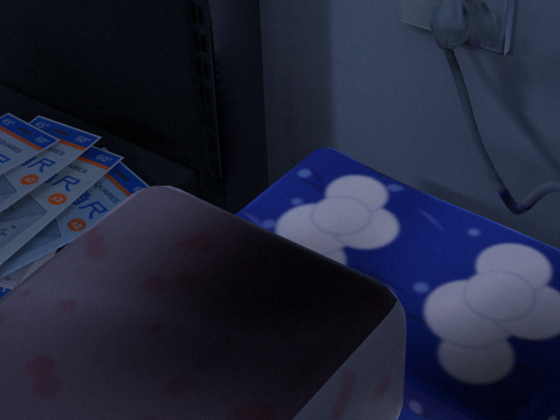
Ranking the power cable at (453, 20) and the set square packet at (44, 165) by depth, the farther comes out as the set square packet.
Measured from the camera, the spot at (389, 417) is 58.6 centimeters away.
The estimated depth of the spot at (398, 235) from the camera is 72.4 centimeters.
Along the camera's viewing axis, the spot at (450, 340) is 66.2 centimeters out.
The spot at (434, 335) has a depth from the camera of 66.5 centimeters.
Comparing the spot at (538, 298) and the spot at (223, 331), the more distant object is the spot at (538, 298).
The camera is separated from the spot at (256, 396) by 51.0 centimeters.
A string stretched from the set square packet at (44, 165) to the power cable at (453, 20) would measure 36.5 centimeters.
